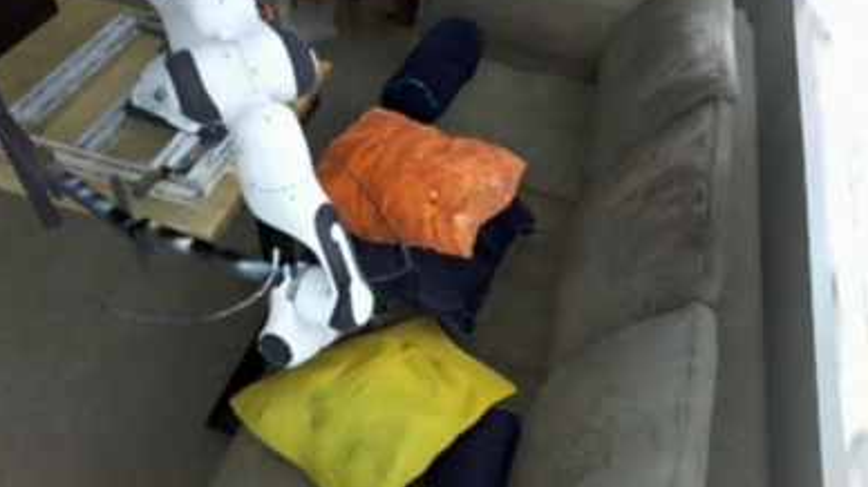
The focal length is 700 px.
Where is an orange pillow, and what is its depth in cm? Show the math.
Position in the image: (403, 157)
Edge pixels: (322, 156), (495, 214)
Size in pixels = √((495 − 322)² + (214 − 156)²) = 182 px
Physical size ≈ 37.7 cm
Distance = focal length × physical size / size in pixels = 700 × 37.7 / 182 = 145.0 cm
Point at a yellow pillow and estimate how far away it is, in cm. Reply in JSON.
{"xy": [379, 380], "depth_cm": 129.9}
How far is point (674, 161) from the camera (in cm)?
146.2
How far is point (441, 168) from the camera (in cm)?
141.8
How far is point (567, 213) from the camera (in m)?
1.87
